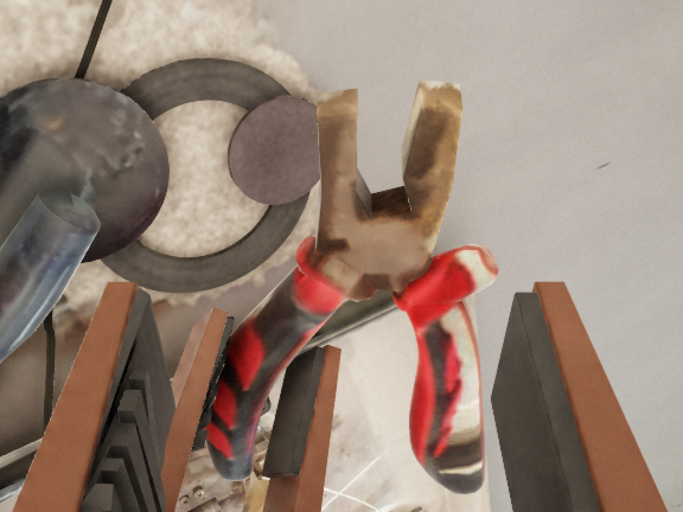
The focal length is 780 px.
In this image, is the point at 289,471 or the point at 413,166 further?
the point at 289,471

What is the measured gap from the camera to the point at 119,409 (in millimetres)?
94

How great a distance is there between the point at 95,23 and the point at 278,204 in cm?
12.9

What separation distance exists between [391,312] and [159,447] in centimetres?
30.9

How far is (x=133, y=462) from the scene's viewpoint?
3.72 inches

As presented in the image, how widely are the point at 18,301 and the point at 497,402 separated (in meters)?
0.264

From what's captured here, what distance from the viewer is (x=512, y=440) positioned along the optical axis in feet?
0.372

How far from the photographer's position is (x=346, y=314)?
0.429 metres

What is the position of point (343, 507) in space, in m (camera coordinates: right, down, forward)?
(0.001, 0.177, 0.545)

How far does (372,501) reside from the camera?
1.825 ft

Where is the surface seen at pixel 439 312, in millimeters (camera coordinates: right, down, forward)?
(26, 15, 206)

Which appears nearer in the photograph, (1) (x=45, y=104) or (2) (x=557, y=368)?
(2) (x=557, y=368)

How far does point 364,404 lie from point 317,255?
0.318 m

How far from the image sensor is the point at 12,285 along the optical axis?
12.93 inches

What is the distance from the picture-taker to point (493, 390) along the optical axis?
12.6 cm

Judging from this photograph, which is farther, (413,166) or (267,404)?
(267,404)

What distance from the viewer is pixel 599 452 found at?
0.091m
